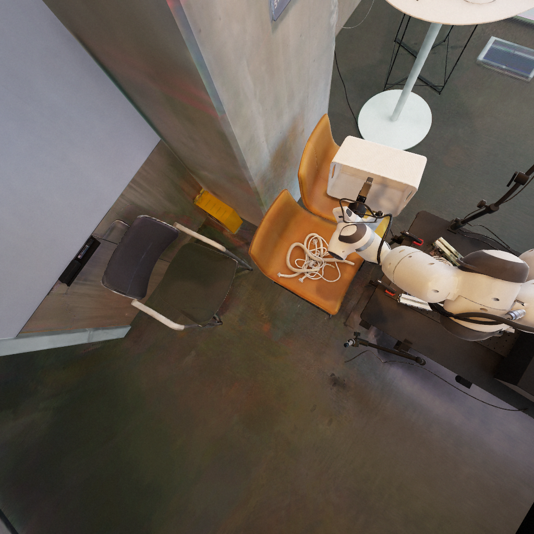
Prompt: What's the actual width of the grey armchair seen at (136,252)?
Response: Around 0.70 m

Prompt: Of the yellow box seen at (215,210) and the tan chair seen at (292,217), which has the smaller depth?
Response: The tan chair

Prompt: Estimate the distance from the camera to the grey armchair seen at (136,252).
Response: Around 1.43 m

